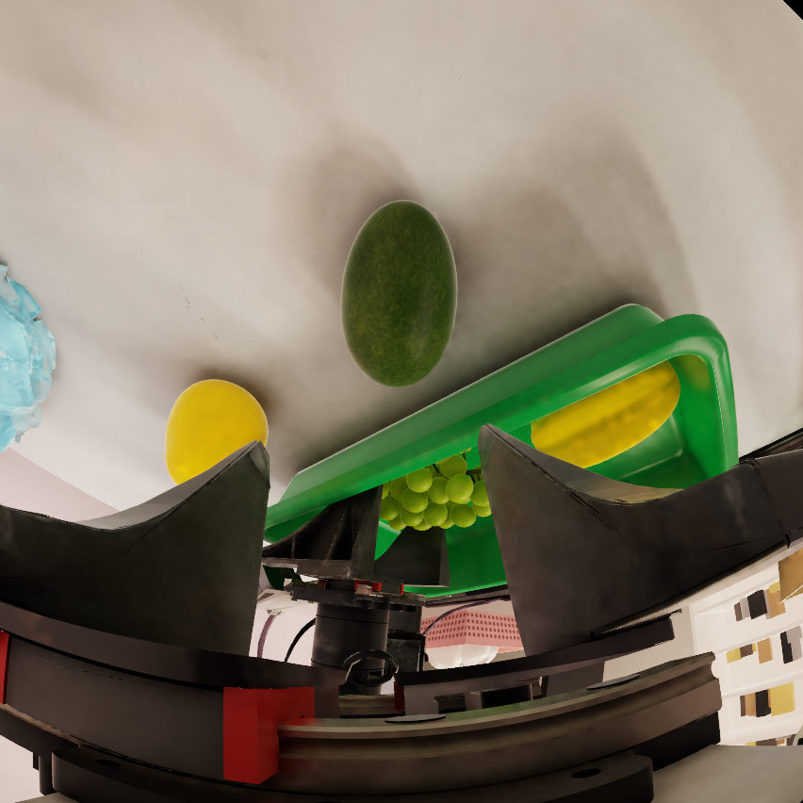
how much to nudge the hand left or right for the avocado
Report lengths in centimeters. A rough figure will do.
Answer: 1 cm right
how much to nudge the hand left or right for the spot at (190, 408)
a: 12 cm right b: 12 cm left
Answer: b
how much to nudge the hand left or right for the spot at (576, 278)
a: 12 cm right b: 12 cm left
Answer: a
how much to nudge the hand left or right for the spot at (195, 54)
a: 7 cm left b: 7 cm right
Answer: a
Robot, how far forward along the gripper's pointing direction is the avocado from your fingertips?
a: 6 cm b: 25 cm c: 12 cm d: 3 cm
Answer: a
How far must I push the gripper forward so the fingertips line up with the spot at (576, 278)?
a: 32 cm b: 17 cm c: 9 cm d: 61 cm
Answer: c
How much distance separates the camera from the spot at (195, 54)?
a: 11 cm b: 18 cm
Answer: a
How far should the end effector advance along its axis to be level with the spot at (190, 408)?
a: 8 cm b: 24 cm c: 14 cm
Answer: a
